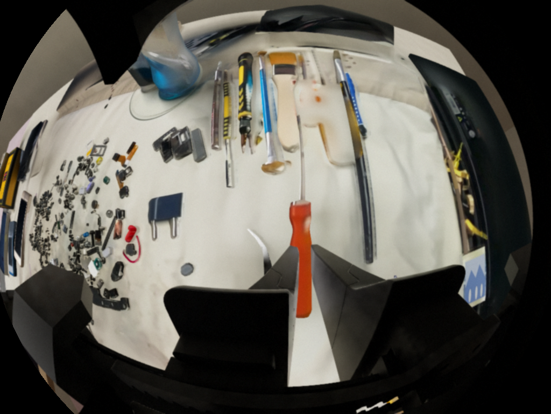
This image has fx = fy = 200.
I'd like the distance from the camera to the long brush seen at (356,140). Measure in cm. 16.7 cm
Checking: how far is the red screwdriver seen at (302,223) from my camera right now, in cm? 10.6 cm
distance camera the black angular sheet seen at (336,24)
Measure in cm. 17.6 cm
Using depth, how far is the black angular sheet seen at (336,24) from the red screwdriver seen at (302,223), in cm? 26.8 cm
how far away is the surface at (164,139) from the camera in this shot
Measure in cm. 17.8 cm
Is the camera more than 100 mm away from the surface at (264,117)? yes
